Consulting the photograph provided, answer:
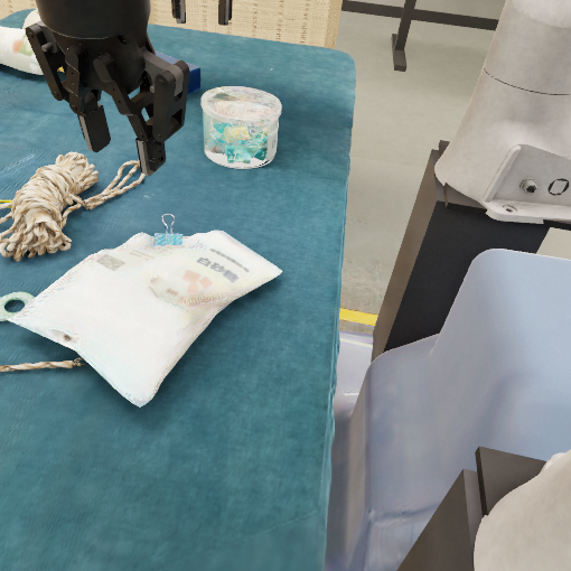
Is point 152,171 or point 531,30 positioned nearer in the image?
point 152,171

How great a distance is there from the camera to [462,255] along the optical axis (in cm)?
69.6

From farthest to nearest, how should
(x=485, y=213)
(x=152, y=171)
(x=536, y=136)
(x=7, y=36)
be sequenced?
(x=7, y=36), (x=485, y=213), (x=536, y=136), (x=152, y=171)

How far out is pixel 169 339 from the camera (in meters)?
0.394

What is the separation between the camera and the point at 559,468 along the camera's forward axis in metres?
0.301

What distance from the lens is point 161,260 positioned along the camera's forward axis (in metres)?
0.452

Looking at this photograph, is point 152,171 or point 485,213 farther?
point 485,213

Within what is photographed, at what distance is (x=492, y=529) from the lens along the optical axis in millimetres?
334

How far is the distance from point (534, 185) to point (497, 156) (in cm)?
5.5

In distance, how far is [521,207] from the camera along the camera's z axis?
63.2 centimetres

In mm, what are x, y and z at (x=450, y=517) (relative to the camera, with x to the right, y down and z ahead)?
(119, 168, 391)

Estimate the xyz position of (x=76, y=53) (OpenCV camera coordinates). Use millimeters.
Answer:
(-149, -166, 356)

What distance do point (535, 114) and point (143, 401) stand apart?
19.90 inches

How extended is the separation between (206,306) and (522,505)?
0.259 metres

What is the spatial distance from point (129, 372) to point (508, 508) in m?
0.265

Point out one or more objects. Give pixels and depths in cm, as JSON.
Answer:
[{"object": "white plastic package", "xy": [132, 324], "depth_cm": 39.3}, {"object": "clear plastic jar", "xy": [247, 143], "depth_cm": 62.6}]

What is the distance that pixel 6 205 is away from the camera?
52.5 centimetres

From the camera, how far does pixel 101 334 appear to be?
392 millimetres
